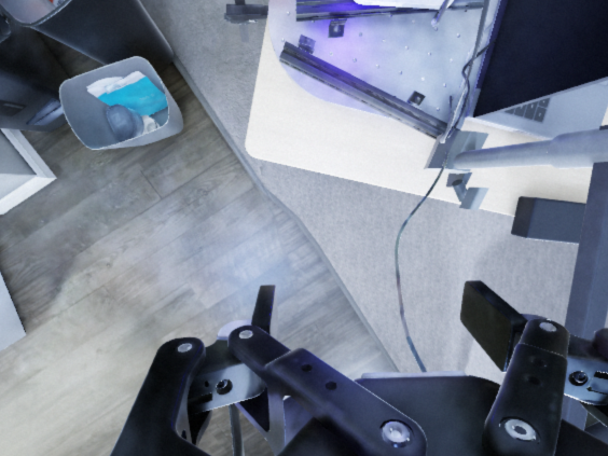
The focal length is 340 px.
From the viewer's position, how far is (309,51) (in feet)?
1.78

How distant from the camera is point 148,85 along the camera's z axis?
1.10 metres

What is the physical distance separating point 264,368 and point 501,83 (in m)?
0.59

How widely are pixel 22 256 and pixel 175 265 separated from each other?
566 millimetres

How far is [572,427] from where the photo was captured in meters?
0.07

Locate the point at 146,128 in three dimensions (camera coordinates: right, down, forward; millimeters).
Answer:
(-576, -360, 1251)

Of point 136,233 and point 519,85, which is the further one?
point 136,233

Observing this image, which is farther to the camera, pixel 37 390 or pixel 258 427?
pixel 37 390

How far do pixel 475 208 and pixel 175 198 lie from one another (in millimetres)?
1095

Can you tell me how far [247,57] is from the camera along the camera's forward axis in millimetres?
1254

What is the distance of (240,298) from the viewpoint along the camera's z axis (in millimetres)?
1387

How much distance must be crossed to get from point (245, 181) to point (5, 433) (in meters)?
1.45

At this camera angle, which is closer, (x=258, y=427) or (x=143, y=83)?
(x=258, y=427)

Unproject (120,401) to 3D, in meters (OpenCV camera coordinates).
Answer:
(-0.776, 0.735, 1.410)

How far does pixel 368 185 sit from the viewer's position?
1356mm

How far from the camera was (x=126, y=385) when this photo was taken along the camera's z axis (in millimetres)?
1402

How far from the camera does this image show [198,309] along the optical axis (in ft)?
4.53
